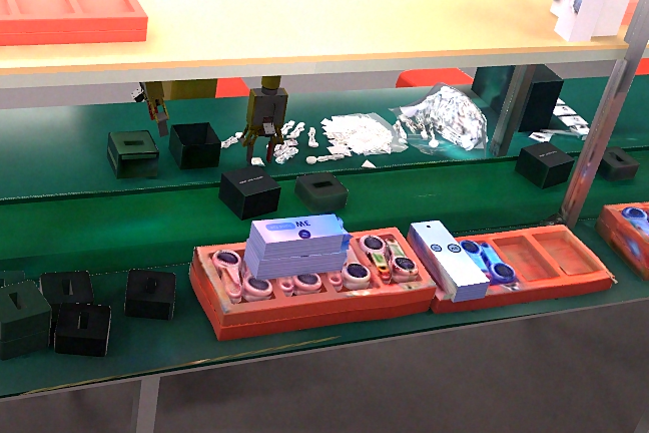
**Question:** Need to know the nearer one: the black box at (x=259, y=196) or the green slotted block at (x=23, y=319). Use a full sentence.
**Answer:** Of the black box at (x=259, y=196) and the green slotted block at (x=23, y=319), the camera is closer to the green slotted block.

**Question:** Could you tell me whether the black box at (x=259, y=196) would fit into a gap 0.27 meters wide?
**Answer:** yes

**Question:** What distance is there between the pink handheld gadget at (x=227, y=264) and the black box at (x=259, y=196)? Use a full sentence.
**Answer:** Going straight from the pink handheld gadget at (x=227, y=264) to the black box at (x=259, y=196) covers 0.33 meters.

